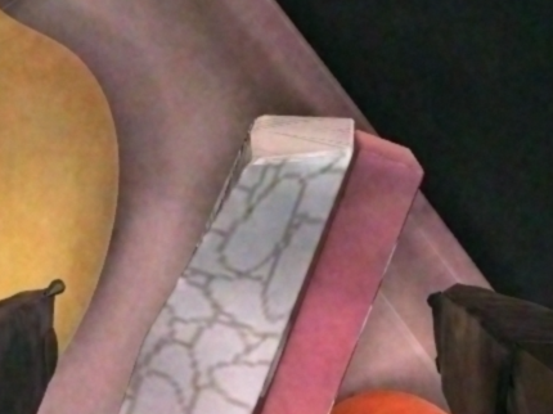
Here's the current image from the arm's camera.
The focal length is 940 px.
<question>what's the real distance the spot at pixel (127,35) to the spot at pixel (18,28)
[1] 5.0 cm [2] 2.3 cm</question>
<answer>2</answer>
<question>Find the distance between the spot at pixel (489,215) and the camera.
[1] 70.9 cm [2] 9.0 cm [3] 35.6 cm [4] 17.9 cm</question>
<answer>4</answer>
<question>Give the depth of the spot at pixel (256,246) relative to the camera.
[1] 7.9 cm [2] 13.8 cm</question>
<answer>2</answer>
